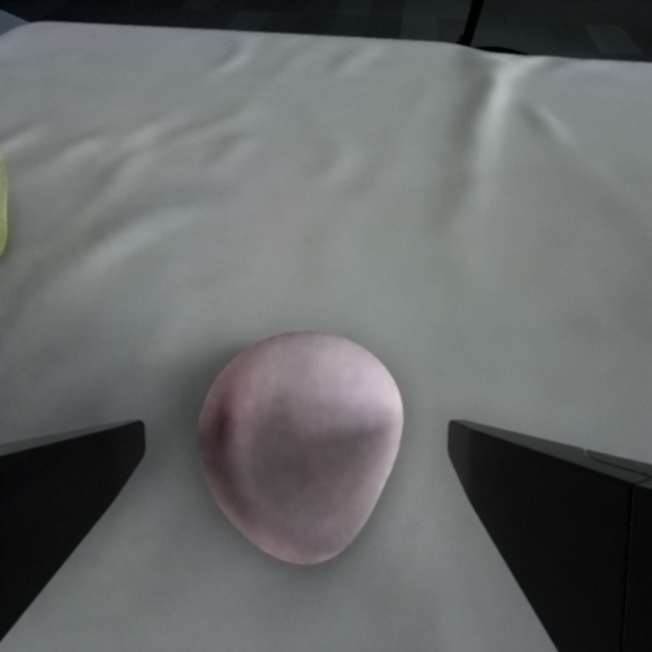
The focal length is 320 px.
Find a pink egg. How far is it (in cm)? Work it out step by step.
Location: (318, 420)
Opposite edges: (249, 539), (344, 338)
Apparent size = sqrt((344 - 249)**2 + (539 - 338)**2) = 222 px
Actual size ~ 6.1 cm
Distance = focal length * actual size / apparent size = 320 * 6.1 / 222 = 8.8 cm
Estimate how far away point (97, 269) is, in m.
0.178
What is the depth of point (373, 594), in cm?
10.5
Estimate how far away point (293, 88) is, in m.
0.285
